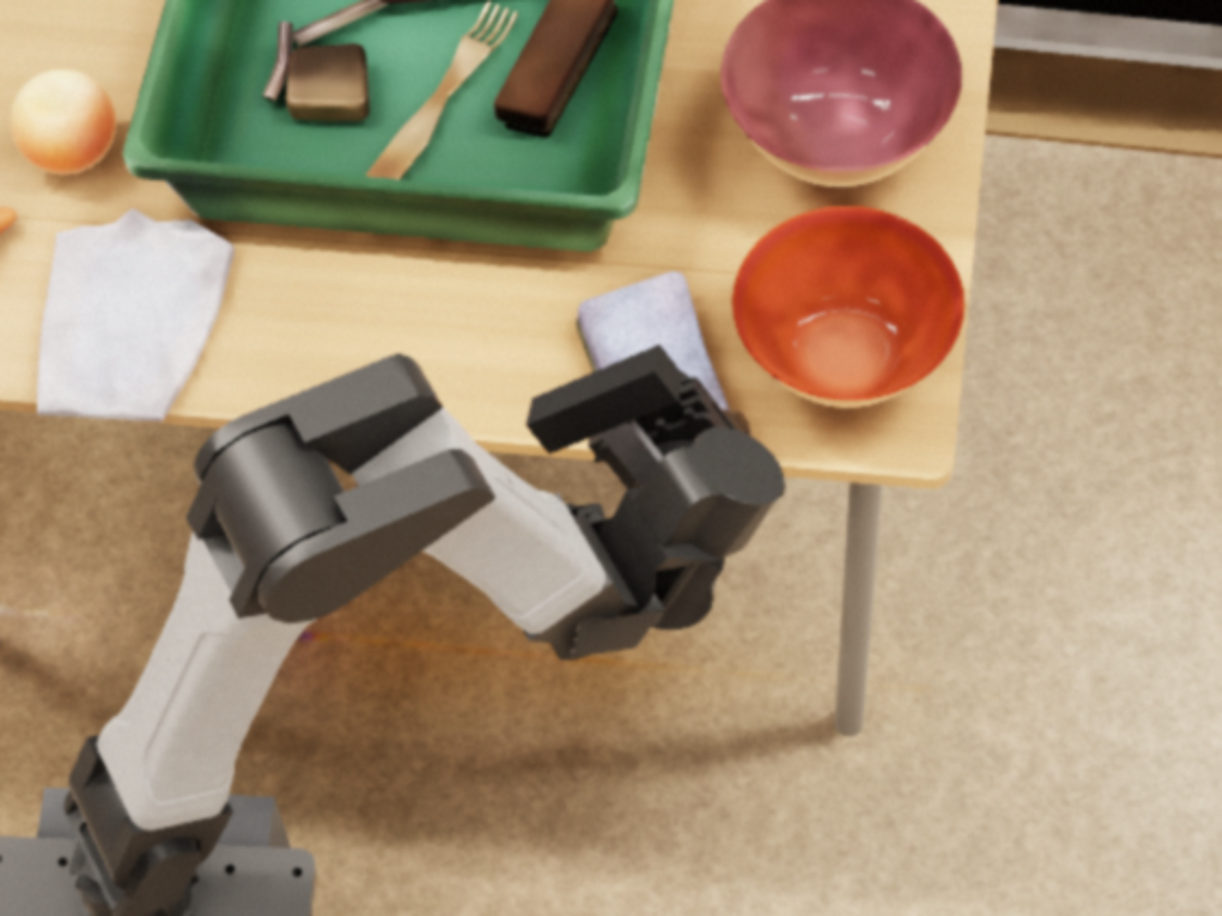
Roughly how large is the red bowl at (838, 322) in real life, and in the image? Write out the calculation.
Actual size ≈ 13.5 cm
Edges: (772, 227), (922, 377)
Size in the image = √((922 − 772)² + (377 − 227)²) = 212 px
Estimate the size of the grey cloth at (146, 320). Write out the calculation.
Actual size ≈ 11.2 cm
Edges: (46, 305), (210, 331)
Size in the image = √((210 − 46)² + (331 − 305)²) = 166 px
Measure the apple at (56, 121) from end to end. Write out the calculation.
Actual size ≈ 7.1 cm
Edges: (8, 121), (116, 121)
Size in the image = 116 − 8 = 108 px
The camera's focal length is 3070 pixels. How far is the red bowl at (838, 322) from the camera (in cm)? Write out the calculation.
Distance = focal length × actual size ÷ size in the image = 3070 × 13.5 ÷ 212 = 195.5 cm
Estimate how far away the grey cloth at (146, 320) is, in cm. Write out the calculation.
Distance = focal length × actual size ÷ size in the image = 3070 × 11.2 ÷ 166 = 207.1 cm
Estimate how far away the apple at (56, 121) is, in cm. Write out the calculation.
Distance = focal length × actual size ÷ size in the image = 3070 × 7.1 ÷ 108 = 201.8 cm
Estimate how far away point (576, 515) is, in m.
1.75
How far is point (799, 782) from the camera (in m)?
2.32
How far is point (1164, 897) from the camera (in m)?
2.26
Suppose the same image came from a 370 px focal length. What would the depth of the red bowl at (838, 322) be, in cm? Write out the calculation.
Distance = focal length × actual size ÷ size in the image = 370 × 13.5 ÷ 212 = 23.6 cm
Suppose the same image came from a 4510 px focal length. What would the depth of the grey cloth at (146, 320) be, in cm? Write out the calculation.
Distance = focal length × actual size ÷ size in the image = 4510 × 11.2 ÷ 166 = 304.3 cm
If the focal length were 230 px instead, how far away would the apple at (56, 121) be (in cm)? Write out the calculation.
Distance = focal length × actual size ÷ size in the image = 230 × 7.1 ÷ 108 = 15.1 cm
